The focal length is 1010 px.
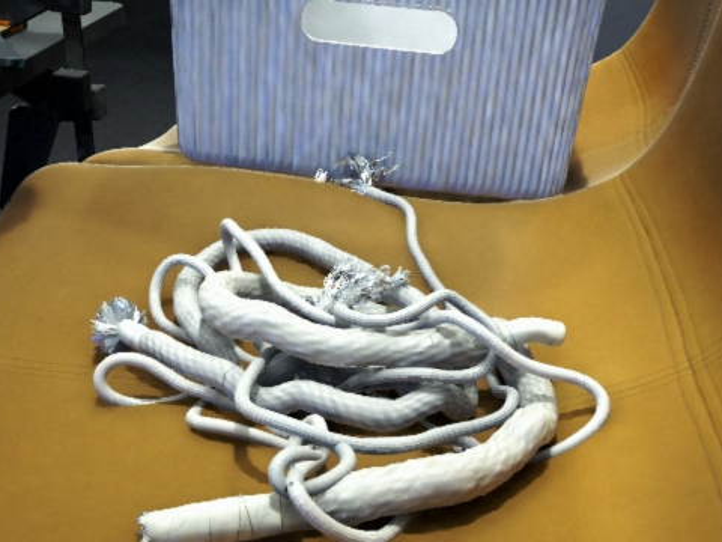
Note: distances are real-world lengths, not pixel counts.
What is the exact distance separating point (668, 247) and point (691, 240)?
0.050 ft

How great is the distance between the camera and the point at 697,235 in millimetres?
535

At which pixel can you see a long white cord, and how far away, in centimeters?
(303, 465), 37.5 centimeters

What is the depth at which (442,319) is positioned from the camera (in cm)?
46.9

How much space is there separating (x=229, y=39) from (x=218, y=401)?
28.3cm

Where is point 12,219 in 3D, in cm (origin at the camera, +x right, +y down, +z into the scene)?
(-21.6, -3.2, 63.2)

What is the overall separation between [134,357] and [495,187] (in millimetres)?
307

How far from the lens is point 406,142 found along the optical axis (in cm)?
67.6

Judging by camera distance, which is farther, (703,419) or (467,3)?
(467,3)

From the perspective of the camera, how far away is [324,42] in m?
0.650

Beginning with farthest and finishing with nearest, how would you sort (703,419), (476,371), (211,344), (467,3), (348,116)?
1. (348,116)
2. (467,3)
3. (211,344)
4. (476,371)
5. (703,419)

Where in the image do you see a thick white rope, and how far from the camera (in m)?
[438, 481], 0.385 m

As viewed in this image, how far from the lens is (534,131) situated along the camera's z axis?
26.08 inches

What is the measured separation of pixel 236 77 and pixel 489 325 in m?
0.286

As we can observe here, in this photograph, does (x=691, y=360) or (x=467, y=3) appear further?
(x=467, y=3)

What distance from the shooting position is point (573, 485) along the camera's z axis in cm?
42.3

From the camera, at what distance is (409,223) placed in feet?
2.047

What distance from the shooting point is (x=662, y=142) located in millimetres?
598

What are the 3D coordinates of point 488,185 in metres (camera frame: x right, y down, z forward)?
(0.087, -0.058, 0.684)
